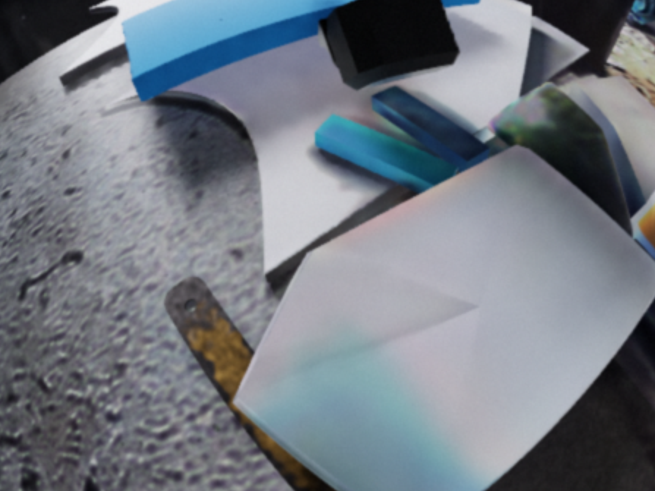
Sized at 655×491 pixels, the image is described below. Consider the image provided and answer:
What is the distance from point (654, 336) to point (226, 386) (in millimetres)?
174

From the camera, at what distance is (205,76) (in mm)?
257

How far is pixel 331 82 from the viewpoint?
0.759 feet

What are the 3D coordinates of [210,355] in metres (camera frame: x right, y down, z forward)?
(-0.051, 0.047, 0.150)

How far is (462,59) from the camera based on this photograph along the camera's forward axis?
236mm

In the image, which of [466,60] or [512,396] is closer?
[512,396]

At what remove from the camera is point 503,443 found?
77 mm

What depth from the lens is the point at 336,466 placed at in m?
0.09

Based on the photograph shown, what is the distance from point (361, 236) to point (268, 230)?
72 mm

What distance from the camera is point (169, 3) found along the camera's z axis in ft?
0.92

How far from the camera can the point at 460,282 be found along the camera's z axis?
10.1 cm

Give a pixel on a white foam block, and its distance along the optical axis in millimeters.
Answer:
[564, 288], 95 millimeters

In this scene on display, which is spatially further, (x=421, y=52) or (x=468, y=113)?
(x=468, y=113)

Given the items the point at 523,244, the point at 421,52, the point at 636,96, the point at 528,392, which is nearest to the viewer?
the point at 528,392

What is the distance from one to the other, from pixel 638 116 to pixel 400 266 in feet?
0.70

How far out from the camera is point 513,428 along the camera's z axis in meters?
0.08

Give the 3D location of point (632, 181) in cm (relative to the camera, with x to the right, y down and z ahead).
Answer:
(16.1, -3.6, 14.8)

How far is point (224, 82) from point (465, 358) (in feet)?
0.81
